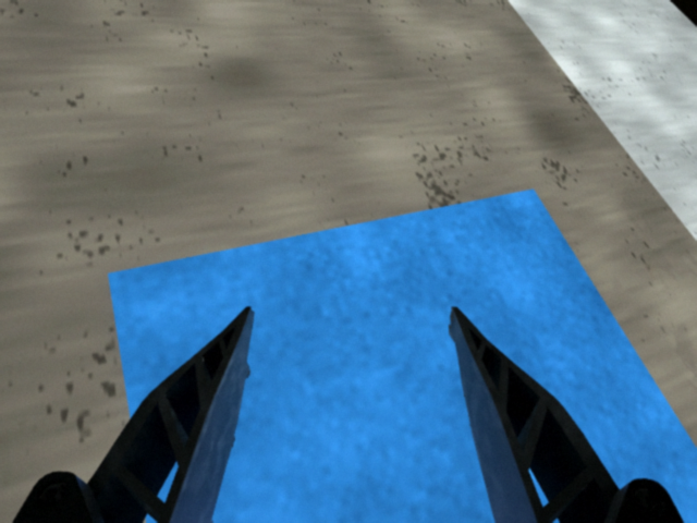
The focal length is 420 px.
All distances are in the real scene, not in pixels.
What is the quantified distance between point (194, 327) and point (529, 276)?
0.745 feet

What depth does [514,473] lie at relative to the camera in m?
0.087

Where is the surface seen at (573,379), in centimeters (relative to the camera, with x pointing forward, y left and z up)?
(26.9, -14.4, -7.6)

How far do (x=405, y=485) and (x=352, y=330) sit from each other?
0.282 feet

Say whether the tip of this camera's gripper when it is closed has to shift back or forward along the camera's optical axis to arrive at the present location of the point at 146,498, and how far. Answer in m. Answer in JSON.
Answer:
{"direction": "back", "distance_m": 0.057}

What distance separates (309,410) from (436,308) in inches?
4.04

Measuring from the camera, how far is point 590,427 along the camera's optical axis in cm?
25.5

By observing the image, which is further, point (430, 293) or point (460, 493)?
point (430, 293)

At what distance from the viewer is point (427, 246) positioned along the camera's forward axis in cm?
29.3

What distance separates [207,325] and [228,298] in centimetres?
1.9

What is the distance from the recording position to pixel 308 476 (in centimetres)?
20.8

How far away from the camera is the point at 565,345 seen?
0.917ft

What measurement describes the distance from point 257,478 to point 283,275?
11.1cm

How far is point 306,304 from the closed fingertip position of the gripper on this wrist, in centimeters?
11.7

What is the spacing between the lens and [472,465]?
229 mm

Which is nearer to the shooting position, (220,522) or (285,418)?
(220,522)

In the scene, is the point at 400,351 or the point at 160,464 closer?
the point at 160,464

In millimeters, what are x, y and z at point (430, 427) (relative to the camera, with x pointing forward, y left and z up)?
(234, -46, -92)

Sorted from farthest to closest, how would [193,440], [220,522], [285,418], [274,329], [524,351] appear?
[524,351], [274,329], [285,418], [220,522], [193,440]

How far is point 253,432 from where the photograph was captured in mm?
212

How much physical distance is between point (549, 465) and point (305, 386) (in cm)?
14.9

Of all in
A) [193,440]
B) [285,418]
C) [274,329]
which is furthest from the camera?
[274,329]

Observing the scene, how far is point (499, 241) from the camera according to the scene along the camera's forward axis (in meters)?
0.310

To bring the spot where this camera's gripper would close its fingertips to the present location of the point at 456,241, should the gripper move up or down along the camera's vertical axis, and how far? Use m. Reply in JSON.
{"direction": "up", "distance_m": 0.034}

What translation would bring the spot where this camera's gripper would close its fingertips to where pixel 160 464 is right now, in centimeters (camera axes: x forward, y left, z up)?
(-3.6, 4.7, -2.9)

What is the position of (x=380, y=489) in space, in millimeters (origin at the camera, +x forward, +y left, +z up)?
(213, -16, -116)

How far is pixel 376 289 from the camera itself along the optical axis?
0.268 meters
